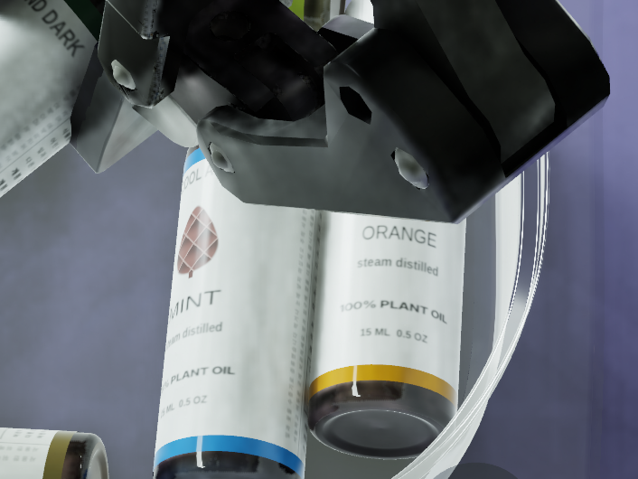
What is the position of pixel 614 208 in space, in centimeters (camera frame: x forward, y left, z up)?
(44.9, -5.0, 0.5)

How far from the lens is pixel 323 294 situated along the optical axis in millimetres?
422

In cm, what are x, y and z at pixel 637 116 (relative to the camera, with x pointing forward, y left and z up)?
(45.6, -5.5, 2.1)

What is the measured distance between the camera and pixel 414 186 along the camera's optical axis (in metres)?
0.309

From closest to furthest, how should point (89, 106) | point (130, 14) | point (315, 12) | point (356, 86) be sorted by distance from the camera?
1. point (356, 86)
2. point (130, 14)
3. point (89, 106)
4. point (315, 12)

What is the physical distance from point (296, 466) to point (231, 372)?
0.018 metres

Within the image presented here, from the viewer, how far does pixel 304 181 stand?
33.1cm

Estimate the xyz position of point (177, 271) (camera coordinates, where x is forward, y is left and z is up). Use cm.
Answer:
(42.6, 2.3, -0.5)

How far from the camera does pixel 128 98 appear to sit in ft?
1.178

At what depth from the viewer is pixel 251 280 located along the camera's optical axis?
16.46 inches

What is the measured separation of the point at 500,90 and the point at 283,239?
122 mm

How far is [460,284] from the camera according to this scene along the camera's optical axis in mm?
425

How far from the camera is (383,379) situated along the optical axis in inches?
16.07

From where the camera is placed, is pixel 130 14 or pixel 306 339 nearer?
pixel 130 14

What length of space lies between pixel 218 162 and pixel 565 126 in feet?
0.178

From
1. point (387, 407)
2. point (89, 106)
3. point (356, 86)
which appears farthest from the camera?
point (387, 407)

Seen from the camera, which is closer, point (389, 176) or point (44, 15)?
point (389, 176)

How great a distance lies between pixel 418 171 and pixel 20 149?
100 millimetres

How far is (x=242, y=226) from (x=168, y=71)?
77 millimetres

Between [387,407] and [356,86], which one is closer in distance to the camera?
[356,86]

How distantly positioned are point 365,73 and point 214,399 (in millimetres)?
117

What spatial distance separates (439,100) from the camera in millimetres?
304

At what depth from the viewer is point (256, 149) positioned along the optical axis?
0.337 m
